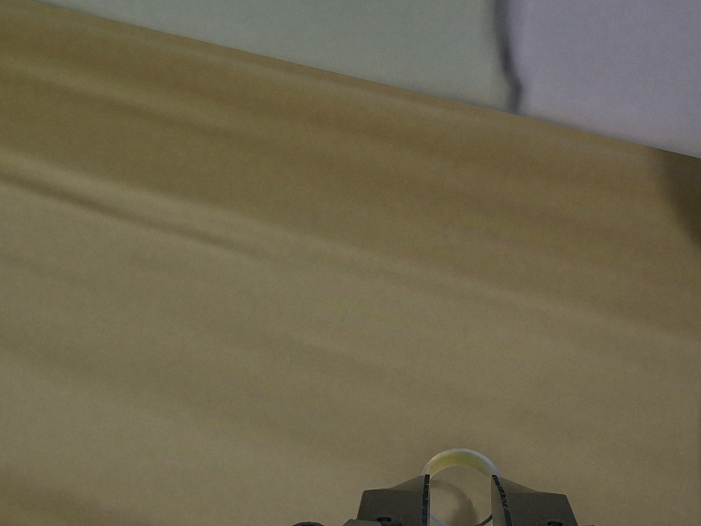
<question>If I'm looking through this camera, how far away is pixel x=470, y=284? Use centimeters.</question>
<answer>29.3</answer>
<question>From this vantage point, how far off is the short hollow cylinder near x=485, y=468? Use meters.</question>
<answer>0.240</answer>
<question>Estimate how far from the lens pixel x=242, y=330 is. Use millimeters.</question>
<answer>291</answer>
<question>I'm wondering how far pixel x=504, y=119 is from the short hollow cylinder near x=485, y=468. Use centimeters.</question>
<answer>12.6</answer>
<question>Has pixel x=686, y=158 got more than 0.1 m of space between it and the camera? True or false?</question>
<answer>true</answer>
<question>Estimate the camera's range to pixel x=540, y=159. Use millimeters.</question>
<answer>312</answer>
